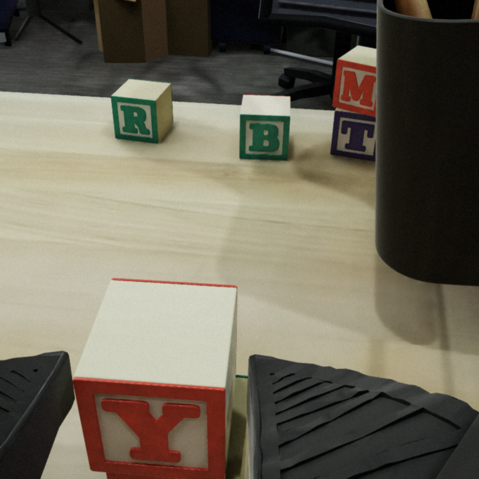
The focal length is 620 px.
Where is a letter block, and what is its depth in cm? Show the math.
Location: (265, 134)
Edge pixels: (263, 159), (266, 95)
Size in pixels = √((266 - 263)² + (159 - 95)²) = 64 px
True size ≈ 4.1 cm
Distance = focal length × true size / size in pixels = 620 × 4.1 / 64 = 39.7 cm
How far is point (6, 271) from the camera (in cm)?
28.2
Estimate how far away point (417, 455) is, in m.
0.078
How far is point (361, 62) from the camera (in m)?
0.345
